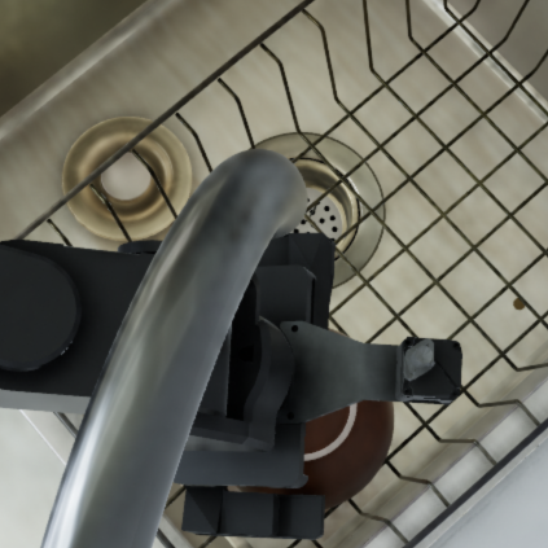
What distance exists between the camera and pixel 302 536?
1.835ft

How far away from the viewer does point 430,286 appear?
2.303ft

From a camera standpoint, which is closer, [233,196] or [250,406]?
[233,196]

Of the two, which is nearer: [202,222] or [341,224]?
[202,222]

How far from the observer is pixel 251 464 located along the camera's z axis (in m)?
0.546

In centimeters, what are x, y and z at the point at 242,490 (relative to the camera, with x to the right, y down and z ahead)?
(-1.7, 11.8, 66.0)

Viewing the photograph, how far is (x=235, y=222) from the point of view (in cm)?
28.5

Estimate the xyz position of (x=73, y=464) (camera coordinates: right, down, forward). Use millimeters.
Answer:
(-43, 41, 258)

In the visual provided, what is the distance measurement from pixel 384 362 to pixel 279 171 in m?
0.233

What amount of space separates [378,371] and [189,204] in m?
0.258

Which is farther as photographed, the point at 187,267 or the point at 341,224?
the point at 341,224

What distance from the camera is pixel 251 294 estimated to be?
51.1 cm

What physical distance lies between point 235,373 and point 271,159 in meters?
0.200

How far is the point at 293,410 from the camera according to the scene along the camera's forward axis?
542 millimetres

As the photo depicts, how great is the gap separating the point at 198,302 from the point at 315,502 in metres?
0.312

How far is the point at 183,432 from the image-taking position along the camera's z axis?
26.1 cm

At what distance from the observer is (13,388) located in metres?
0.441
